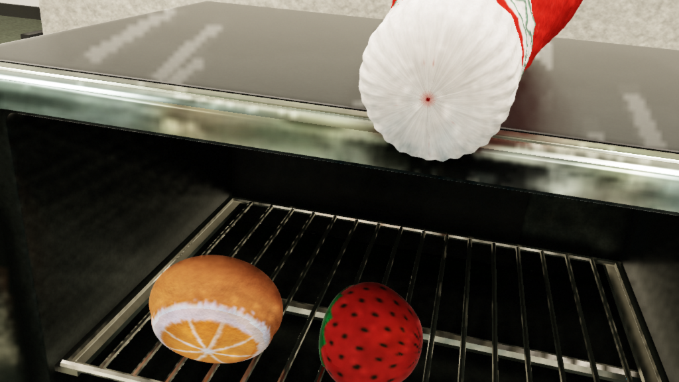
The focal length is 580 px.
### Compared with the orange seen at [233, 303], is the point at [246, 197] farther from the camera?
Yes.

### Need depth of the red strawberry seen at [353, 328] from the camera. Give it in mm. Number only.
234

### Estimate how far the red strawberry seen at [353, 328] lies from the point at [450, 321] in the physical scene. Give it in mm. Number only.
131

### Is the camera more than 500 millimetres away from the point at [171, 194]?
No.

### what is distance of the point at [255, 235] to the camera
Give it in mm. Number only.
428

